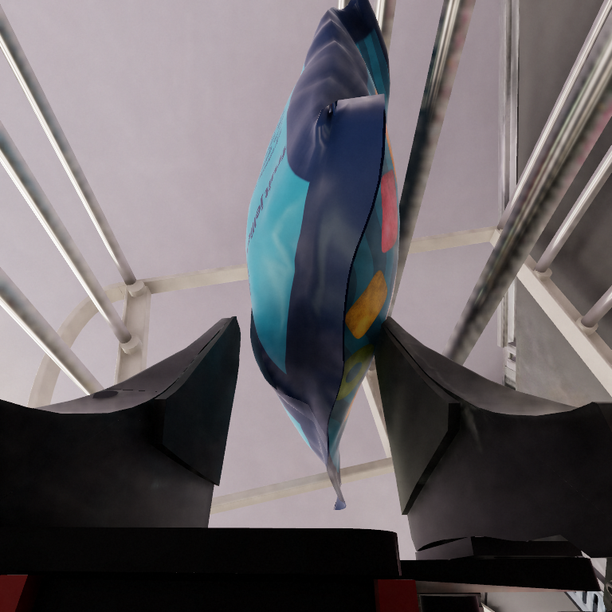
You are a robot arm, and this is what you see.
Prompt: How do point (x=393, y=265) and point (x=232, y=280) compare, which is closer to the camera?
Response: Point (x=393, y=265).

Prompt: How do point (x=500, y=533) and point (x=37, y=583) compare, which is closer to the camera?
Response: Point (x=37, y=583).

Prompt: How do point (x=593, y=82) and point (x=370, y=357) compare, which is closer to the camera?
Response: Point (x=593, y=82).

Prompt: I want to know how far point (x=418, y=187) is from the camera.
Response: 0.146 metres.

